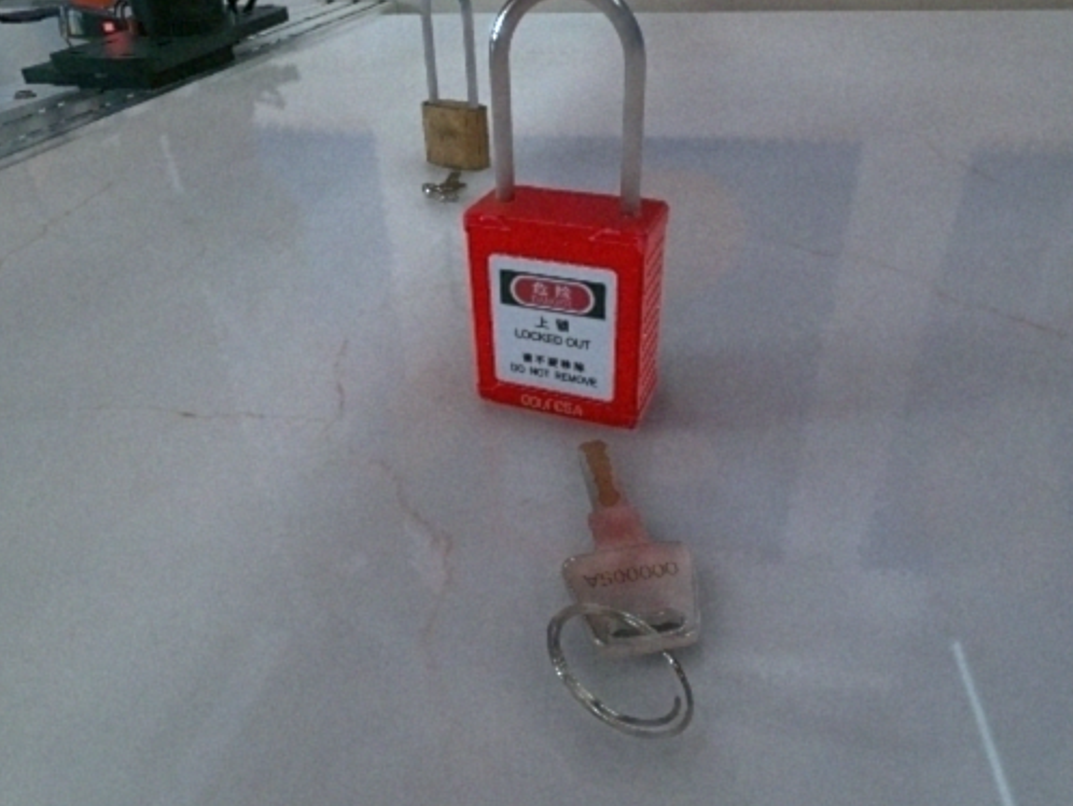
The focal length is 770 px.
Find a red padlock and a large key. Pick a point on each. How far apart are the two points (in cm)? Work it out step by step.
Red padlock: at (526, 244), depth ≈ 15.4 cm
Large key: at (632, 589), depth ≈ 12.6 cm
Difference in the image plane ≈ 6.4 cm
Depth difference = 15.4 − 12.6 = 2.8 cm
Distance = √(difference in the image plane² + depth difference²) = √(6.4² + 2.8²) = 7.0 cm
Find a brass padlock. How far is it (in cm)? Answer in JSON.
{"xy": [447, 123], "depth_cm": 32.1}
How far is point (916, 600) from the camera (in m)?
0.127
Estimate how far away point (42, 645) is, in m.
0.124
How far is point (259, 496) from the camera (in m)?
0.154
